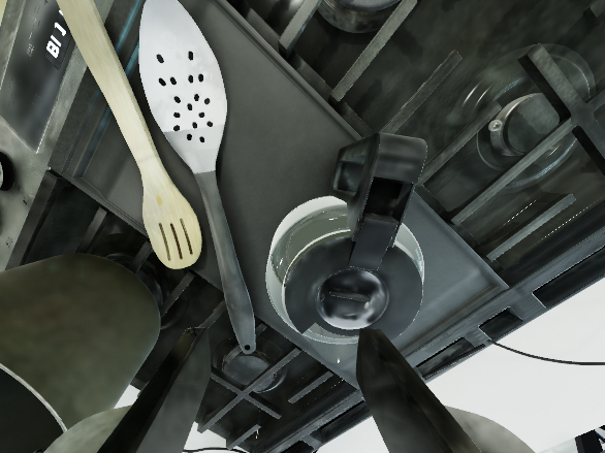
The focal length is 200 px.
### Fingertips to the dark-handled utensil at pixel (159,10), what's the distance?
Close to 9.9 in.

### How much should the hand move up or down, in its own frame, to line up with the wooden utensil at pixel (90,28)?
Estimate: 7.6 in up.

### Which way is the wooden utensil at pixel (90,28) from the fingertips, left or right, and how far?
From here, 6.1 in to the left.

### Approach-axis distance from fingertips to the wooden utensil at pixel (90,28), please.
Something like 5.0 in.

